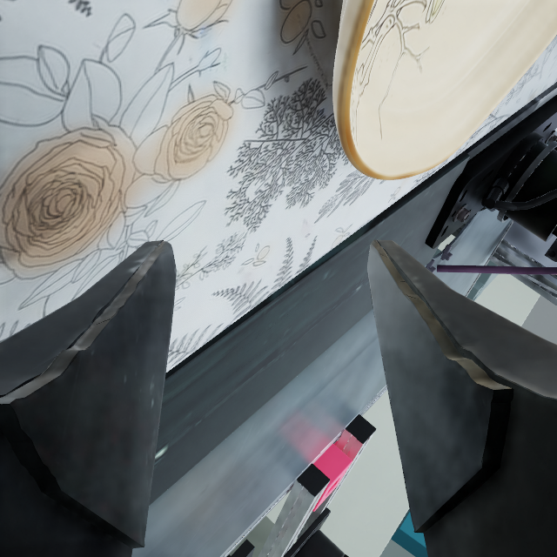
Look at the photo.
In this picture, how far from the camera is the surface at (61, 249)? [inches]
~6.2 in
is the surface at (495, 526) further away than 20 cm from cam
Nope
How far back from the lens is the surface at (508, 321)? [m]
~0.096 m
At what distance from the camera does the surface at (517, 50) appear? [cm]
~28.3 cm
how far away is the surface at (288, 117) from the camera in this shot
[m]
~0.205 m
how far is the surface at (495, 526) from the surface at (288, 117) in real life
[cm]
~15.1 cm
